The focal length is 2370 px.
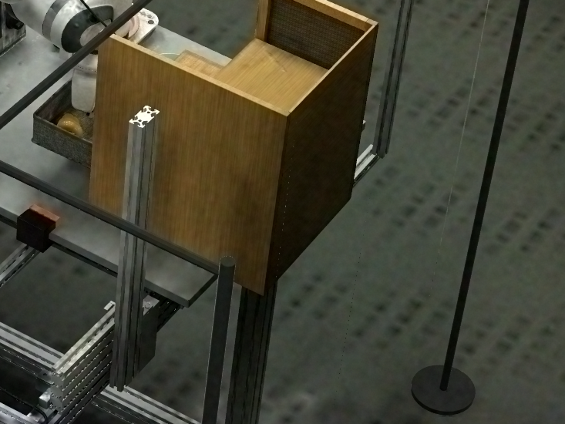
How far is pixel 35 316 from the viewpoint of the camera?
518.9 centimetres

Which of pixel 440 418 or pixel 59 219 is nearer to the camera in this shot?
pixel 59 219

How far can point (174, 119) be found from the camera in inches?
154.77

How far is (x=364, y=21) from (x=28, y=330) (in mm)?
1459

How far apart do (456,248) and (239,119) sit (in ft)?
5.650

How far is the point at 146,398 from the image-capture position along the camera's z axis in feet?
16.097

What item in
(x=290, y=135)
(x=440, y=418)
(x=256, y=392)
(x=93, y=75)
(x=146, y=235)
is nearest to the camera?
(x=146, y=235)

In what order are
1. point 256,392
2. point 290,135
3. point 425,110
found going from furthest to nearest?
point 425,110, point 256,392, point 290,135

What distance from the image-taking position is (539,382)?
17.038ft

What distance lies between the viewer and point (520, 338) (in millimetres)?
5292

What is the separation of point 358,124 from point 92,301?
1.285 meters

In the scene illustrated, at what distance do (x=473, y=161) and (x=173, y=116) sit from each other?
6.289 feet

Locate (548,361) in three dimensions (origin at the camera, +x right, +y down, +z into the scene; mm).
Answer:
(587, 331, 5244)

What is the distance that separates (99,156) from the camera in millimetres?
4076

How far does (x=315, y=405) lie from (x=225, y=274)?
97.78 inches

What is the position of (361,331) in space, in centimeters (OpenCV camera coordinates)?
(17.6, 26.4, 525.7)

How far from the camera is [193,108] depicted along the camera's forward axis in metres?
3.893

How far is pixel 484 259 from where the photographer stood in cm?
547.5

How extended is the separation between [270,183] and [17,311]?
4.721 feet

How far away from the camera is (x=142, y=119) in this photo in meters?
3.721

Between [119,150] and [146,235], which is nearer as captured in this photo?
[146,235]

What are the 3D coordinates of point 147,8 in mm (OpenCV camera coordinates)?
(-344, -518, 6057)

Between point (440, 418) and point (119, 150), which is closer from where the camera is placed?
point (119, 150)
